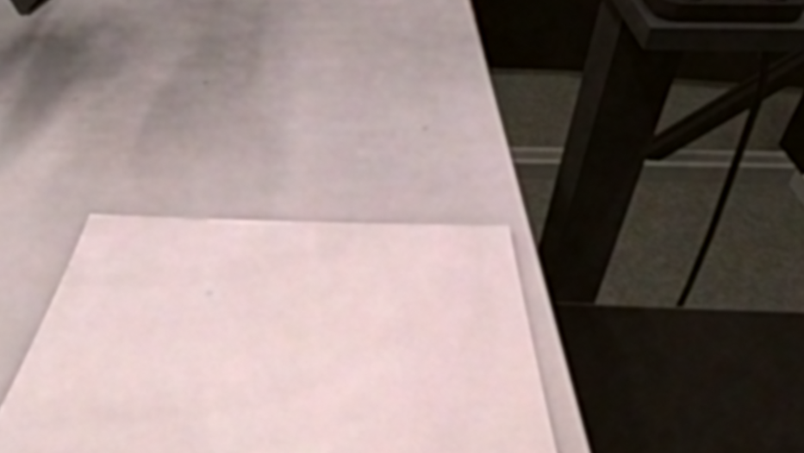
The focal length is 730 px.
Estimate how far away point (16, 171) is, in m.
0.288
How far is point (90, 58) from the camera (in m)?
0.358
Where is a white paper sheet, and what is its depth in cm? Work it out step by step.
Pixel: (229, 368)
Edges: (27, 352), (538, 369)
Size in the image = √((538 − 27)² + (369 − 352)²) = 511 px
Real size ≈ 14.8 cm
Distance = focal length × real size ÷ size in the image = 730 × 14.8 ÷ 511 = 21.1 cm
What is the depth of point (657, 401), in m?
0.410
